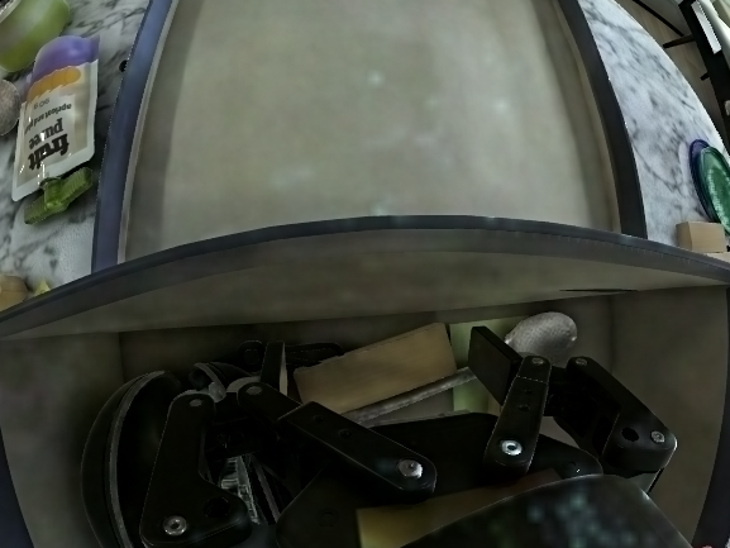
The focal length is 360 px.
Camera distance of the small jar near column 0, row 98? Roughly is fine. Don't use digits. Fourteen centimetres
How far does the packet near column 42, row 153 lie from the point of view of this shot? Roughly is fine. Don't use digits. Fifteen centimetres
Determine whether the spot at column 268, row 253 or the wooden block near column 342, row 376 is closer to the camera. The spot at column 268, row 253
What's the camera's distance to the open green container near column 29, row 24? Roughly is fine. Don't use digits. Fourteen centimetres
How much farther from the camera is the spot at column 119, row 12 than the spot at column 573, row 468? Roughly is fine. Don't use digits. Twelve centimetres
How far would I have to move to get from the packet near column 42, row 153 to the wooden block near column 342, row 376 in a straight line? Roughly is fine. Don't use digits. Twenty-three centimetres
